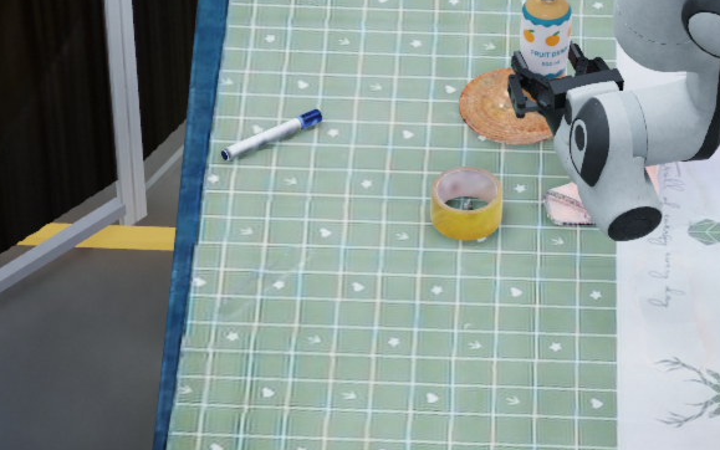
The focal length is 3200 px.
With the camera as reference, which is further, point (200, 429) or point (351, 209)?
point (351, 209)

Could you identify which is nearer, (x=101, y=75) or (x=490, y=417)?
(x=490, y=417)

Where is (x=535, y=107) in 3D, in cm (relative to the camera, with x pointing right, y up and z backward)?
(22.0, 14.8, -401.5)

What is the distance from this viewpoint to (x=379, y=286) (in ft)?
13.18

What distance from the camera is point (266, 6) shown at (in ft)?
14.53

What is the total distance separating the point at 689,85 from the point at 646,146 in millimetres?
89

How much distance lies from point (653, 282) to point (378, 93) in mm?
504

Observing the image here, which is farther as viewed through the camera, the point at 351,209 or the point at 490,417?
the point at 351,209

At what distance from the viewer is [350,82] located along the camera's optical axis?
4.31m

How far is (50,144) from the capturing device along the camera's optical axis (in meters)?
4.94

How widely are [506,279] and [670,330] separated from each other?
22.0cm

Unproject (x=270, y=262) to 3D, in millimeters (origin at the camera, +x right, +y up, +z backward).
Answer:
(-113, -48, -4049)

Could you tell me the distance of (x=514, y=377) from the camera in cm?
389.7

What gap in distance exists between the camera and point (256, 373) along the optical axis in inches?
153.76

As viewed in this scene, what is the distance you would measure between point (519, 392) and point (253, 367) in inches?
12.88

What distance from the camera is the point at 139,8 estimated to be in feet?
16.21

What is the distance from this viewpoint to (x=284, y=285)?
401.9 cm
